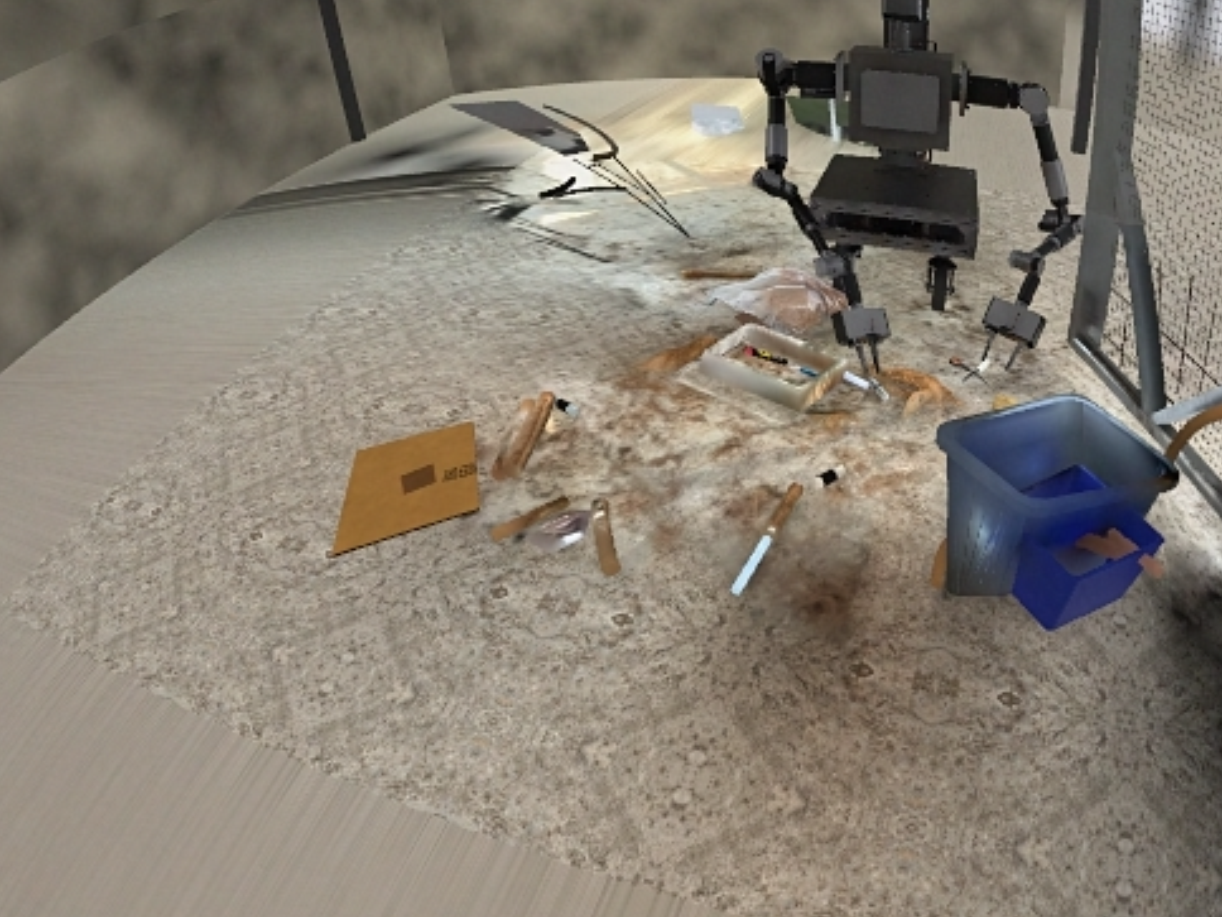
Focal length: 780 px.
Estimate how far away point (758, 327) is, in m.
2.120
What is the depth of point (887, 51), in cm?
180.4
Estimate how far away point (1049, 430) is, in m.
1.471
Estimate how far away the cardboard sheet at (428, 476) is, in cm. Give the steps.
True size ≈ 35.4 cm
Edge pixels: (343, 504), (476, 462)
Size in the image = √((476 - 343)² + (504 - 462)²) = 139 px
Depth = focal length · true size / size in the image = 780 · 35.4 / 139 = 198.6 cm
